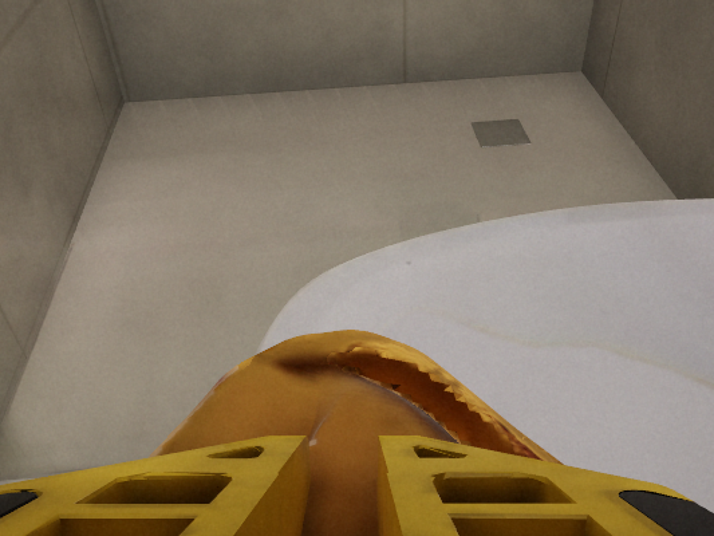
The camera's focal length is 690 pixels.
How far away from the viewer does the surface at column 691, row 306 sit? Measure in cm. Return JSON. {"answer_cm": 37.2}
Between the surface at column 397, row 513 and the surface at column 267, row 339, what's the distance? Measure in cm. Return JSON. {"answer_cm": 32.0}
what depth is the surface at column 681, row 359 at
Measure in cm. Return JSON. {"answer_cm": 34.4}
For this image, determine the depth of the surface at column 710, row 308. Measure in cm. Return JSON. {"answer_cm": 37.0}
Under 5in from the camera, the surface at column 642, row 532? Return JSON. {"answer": true}
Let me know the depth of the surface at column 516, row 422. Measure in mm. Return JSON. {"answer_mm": 320}
